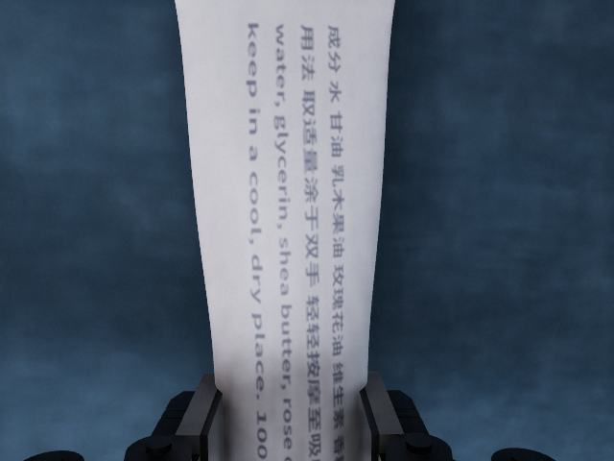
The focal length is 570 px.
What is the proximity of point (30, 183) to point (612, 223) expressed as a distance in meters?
0.178

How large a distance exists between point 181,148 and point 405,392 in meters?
0.106

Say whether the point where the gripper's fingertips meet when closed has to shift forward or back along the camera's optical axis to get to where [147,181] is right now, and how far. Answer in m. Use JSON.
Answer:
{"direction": "forward", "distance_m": 0.025}

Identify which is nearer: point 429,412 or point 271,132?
point 271,132

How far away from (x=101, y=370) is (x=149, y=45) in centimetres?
10.3

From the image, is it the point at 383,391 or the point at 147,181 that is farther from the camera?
the point at 147,181

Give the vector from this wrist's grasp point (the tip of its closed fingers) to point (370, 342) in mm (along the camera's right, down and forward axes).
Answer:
(24, -12, 38)

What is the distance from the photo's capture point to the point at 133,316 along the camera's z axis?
181 millimetres

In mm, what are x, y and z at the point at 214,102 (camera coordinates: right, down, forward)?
(-20, -28, 125)

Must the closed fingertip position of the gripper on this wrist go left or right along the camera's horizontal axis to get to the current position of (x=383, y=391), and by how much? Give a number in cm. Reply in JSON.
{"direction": "right", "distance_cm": 2.2}

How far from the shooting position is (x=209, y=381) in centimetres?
14.1

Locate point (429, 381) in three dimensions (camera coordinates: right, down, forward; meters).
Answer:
(0.040, 0.050, 0.188)

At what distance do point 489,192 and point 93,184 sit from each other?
0.393 ft

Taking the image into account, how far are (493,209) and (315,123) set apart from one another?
3.03 inches

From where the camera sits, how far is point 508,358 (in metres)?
0.186

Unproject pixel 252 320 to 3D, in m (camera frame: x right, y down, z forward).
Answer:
(-0.012, 0.020, 0.128)

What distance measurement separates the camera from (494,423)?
0.191 meters

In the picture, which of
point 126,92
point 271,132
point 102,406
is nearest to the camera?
point 271,132

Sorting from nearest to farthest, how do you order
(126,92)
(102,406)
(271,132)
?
(271,132), (126,92), (102,406)

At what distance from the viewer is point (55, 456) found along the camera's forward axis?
10.1 cm

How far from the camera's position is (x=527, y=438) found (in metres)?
0.193

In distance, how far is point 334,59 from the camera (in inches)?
4.93

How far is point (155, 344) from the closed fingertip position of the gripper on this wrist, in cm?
5.9

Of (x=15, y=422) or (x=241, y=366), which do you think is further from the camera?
(x=15, y=422)

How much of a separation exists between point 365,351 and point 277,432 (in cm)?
2.8

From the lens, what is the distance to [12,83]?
0.164 metres

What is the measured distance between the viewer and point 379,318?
0.182 meters
